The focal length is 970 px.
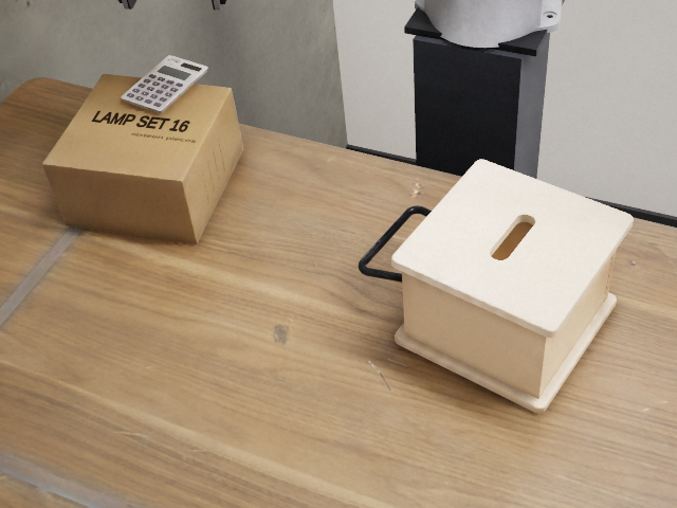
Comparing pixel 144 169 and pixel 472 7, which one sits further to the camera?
pixel 472 7

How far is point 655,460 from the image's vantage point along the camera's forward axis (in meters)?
0.784

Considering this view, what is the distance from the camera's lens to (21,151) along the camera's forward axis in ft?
3.691

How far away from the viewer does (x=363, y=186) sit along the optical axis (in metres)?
1.037

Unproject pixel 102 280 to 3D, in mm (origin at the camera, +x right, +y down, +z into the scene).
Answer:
(-237, 27, 970)

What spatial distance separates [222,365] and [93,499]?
16.4 cm

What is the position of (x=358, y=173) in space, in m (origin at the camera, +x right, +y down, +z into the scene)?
(0.021, -0.088, 1.053)

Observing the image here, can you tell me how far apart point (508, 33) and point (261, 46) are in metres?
0.702

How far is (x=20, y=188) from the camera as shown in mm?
1079

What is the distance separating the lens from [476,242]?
0.812 metres

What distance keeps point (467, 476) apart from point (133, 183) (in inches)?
16.81

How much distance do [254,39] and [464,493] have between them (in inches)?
45.71

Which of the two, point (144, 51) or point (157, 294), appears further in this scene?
point (144, 51)

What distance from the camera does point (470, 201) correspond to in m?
0.847

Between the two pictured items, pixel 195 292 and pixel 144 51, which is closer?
pixel 195 292

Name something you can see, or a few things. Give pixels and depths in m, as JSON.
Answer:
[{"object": "cardboard box", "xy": [127, 157], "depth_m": 0.963}, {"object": "calculator", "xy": [182, 74], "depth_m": 1.041}, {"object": "black handle", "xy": [381, 272], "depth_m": 0.875}, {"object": "wooden box", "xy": [556, 305], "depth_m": 0.759}]

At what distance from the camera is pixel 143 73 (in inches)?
57.61

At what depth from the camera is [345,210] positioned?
3.327 feet
